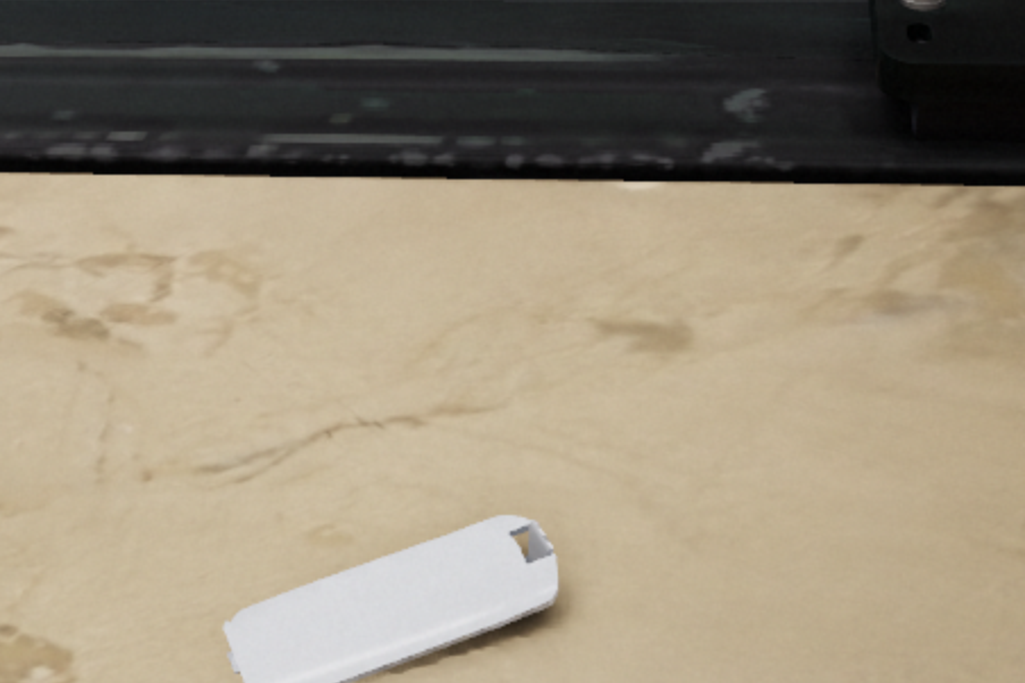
Prompt: If you measured the white battery cover with a tape, what would you get along its longest side? I need it in inches. Digits only.
Response: 2.5

